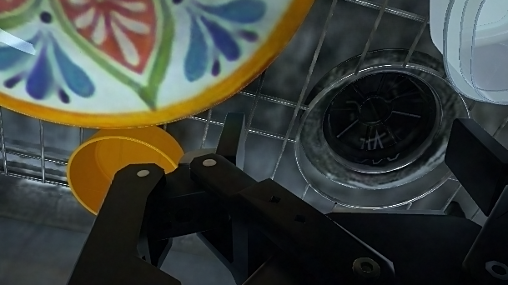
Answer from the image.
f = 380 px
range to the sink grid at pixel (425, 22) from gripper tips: 90 millimeters
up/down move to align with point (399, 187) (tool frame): 112 millimeters down
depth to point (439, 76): 234 millimeters
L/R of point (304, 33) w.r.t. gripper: left
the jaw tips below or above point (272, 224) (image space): above
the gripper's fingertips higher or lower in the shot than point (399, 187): higher
